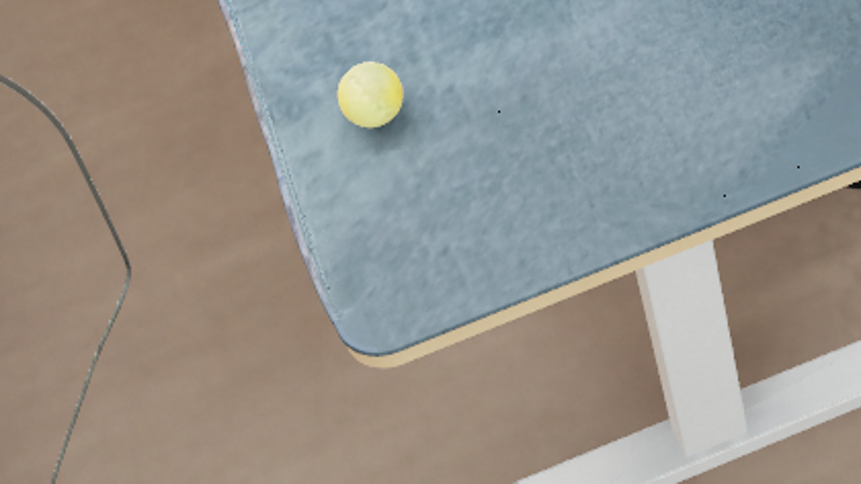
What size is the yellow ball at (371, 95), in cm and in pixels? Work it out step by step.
Real size: about 6.2 cm
Edges: (371, 61), (371, 126)
Size in the image = 126 - 61 = 65 px
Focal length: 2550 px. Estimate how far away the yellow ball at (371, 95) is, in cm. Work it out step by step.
Distance = focal length * real size / size in the image = 2550 * 6.2 / 65 = 243.2 cm
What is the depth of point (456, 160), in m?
2.43
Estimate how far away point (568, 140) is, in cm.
242.3
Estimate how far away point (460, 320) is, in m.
2.31
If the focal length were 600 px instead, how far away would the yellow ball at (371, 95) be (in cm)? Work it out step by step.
Distance = focal length * real size / size in the image = 600 * 6.2 / 65 = 57.2 cm
